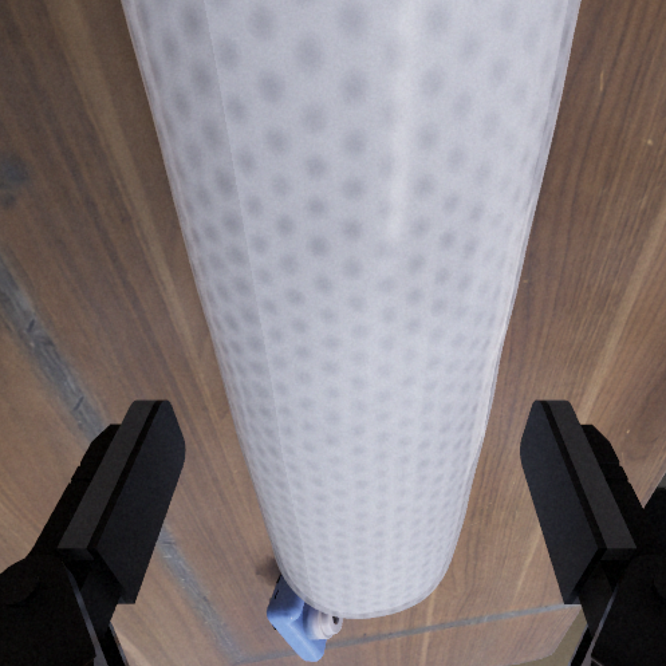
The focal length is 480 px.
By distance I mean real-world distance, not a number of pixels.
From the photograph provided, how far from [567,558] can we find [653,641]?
2.4 cm

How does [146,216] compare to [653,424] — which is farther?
[653,424]

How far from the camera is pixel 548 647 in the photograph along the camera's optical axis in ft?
2.370

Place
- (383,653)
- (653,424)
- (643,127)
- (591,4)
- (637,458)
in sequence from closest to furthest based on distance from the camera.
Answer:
(591,4) < (643,127) < (653,424) < (637,458) < (383,653)

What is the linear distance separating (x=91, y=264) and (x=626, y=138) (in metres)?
0.278

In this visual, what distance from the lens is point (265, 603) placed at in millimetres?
512

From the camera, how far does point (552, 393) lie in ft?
1.149

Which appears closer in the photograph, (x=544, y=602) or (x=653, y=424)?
(x=653, y=424)

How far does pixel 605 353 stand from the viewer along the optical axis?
0.329 metres

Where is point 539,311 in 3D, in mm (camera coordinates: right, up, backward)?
(133, 14, -300)

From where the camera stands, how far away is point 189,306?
27.3 centimetres

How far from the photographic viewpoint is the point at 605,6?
199 millimetres

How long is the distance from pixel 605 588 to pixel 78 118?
0.795ft

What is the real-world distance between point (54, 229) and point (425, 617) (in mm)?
588

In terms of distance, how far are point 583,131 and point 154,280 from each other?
0.232 metres

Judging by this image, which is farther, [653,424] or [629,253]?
[653,424]

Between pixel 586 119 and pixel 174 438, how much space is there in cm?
23.4

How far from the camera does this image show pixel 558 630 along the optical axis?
67.8 centimetres

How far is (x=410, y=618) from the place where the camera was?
584 mm

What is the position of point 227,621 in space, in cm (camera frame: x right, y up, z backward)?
(-11.4, -31.4, -52.7)

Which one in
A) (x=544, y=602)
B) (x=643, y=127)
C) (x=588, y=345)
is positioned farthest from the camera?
(x=544, y=602)

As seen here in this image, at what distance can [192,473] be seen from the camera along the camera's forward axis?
0.365 m

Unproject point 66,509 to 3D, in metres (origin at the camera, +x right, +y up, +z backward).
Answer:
(-0.050, -0.034, -0.095)
